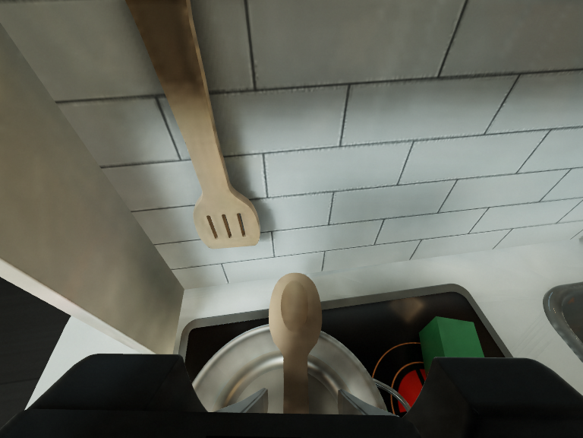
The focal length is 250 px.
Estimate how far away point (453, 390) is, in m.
0.04
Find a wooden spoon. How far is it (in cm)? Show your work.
Pixel: (304, 315)
Opposite edges: (274, 343), (316, 343)
Span in pixels = 316 − 274 = 42 px
Physical span ≈ 2.7 cm
Distance from the camera = focal length × physical span ÷ span in pixels = 250 × 2.7 ÷ 42 = 16.1 cm
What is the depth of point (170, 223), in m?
0.19
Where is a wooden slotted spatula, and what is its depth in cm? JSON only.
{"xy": [190, 85], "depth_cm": 10.1}
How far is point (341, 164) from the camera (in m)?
0.17
